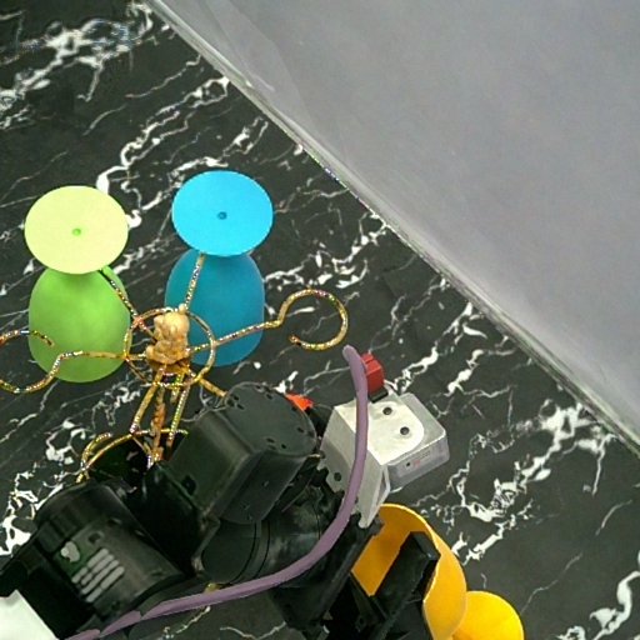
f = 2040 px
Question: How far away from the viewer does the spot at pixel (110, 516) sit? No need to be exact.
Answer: 1.1m

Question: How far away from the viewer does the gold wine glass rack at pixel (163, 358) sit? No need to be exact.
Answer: 1.5m

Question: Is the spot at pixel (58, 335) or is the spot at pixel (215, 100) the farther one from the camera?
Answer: the spot at pixel (215, 100)

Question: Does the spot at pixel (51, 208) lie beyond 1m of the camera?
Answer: yes

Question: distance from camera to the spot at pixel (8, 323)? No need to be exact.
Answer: 1.8m

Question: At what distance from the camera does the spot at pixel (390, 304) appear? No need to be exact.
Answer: 1.9m

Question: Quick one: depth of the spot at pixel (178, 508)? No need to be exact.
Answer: 1.1m

